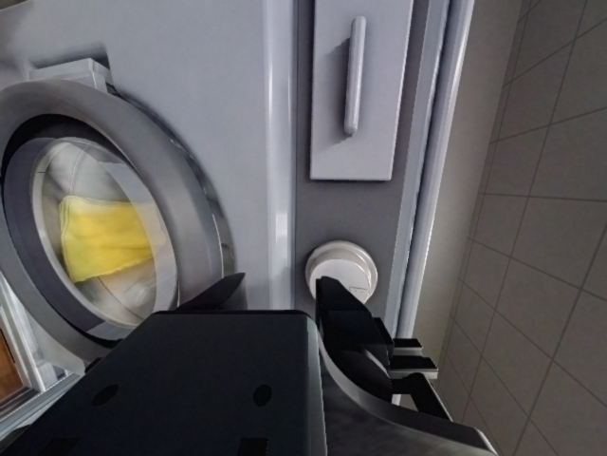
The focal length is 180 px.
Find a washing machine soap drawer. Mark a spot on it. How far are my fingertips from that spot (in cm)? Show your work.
Where the fingertips would meet: at (280, 286), depth: about 10.0 cm
Washing machine soap drawer: at (367, 137), depth: about 10.8 cm
Forward = object depth - fingertip depth = 10.8 - 10.0 = 0.8 cm
Right of the fingertips: about 5.0 cm
Down from the fingertips: about -8.4 cm
Straight-line distance = sqrt(forward^2 + right^2 + down^2) = sqrt(0.8^2 + 5.0^2 + (-8.4)^2) = 9.8 cm
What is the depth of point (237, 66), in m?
0.107
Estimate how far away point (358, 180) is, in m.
0.116
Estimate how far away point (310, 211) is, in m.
0.131
